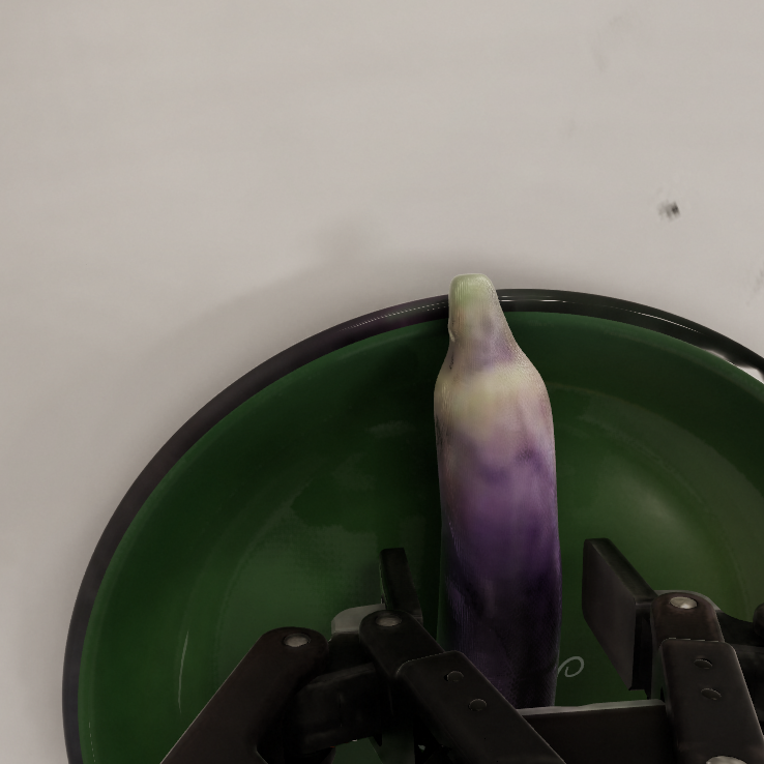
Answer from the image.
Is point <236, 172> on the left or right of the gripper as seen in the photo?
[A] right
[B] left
B
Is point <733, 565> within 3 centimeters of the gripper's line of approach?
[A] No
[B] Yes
A
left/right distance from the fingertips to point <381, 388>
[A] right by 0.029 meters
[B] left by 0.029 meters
B
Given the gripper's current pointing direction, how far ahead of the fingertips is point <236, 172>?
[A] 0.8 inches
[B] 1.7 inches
A
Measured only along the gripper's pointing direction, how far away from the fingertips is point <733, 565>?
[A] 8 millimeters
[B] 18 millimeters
B
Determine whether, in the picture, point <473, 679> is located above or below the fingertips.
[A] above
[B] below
B
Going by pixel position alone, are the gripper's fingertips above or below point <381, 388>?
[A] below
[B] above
A
